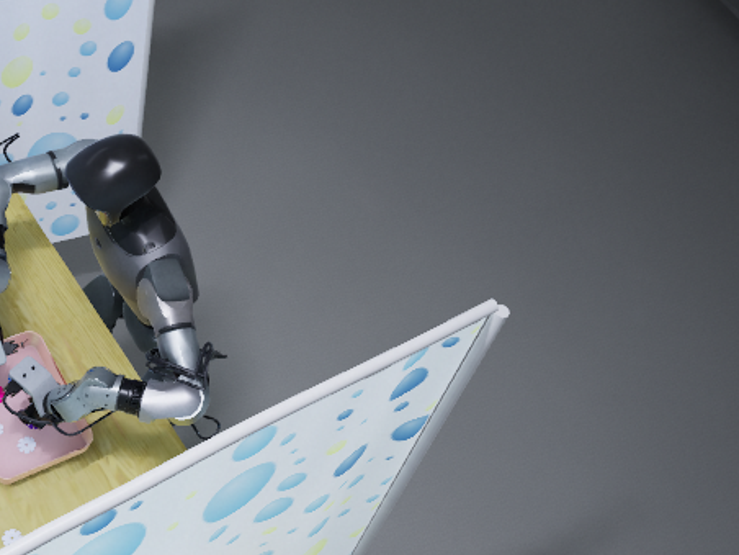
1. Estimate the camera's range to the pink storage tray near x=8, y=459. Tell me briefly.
About 1.92 m.
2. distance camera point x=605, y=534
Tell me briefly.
Approximately 2.97 m.
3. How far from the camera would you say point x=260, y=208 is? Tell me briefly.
3.34 m or so.
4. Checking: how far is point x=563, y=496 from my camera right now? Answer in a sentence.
I'd say 3.01 m.
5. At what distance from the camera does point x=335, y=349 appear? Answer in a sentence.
I'd say 3.11 m.
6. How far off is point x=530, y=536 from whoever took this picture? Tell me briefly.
Somewhere near 2.91 m.
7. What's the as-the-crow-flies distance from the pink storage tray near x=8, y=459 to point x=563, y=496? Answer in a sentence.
They're about 1.60 m apart.
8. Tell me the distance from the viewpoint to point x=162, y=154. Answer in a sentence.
It's 3.37 m away.
